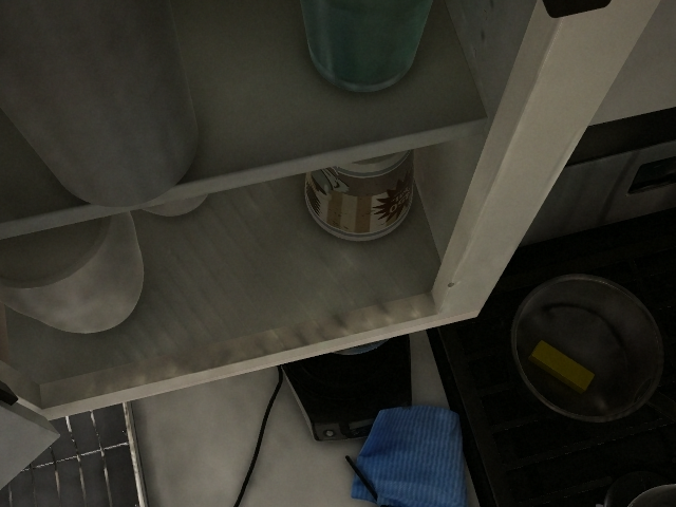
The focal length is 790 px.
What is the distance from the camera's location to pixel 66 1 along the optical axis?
0.856 feet

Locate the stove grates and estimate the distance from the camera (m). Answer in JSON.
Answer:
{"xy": [496, 469], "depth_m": 1.043}

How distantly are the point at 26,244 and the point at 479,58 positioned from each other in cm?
28.9

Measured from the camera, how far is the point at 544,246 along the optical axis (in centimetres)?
116.4

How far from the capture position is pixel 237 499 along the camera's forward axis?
1056mm

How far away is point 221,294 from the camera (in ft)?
2.056

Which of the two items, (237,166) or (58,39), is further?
(237,166)

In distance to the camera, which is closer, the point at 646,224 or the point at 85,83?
the point at 85,83

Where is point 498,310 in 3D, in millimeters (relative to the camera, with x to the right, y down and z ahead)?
(227, 80, 1126)

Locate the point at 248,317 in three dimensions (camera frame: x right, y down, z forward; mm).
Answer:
(-70, 50, 620)

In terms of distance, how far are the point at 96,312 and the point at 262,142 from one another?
0.613ft

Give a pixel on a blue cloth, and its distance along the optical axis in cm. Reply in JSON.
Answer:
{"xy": [420, 456], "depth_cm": 107.0}

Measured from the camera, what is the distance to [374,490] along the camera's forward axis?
3.446 feet

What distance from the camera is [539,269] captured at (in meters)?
1.149

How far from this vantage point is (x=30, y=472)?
105.7cm

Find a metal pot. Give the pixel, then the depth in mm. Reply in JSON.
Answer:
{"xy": [575, 306], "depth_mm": 1113}

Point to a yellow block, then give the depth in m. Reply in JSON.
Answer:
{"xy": [579, 373], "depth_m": 1.058}

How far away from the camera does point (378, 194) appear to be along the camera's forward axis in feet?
1.900

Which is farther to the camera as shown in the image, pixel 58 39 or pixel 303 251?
pixel 303 251

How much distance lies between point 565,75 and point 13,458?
0.440 meters

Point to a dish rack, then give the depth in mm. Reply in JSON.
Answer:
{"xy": [128, 413], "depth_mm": 977}

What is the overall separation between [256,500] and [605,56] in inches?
34.22
